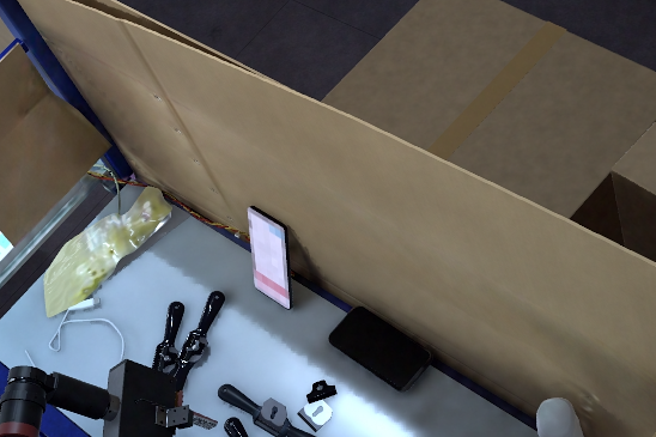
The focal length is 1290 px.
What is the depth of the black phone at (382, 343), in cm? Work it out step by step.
Physical size ≈ 7.7 cm
Edge pixels: (365, 369), (394, 327)
Size in pixels = √((394 - 365)² + (369 - 327)²) = 51 px
Distance from the camera = focal length × physical size / size in pixels = 1290 × 7.7 / 51 = 194.8 cm
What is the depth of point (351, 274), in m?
1.855
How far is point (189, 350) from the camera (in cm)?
197.5
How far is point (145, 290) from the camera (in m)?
2.094
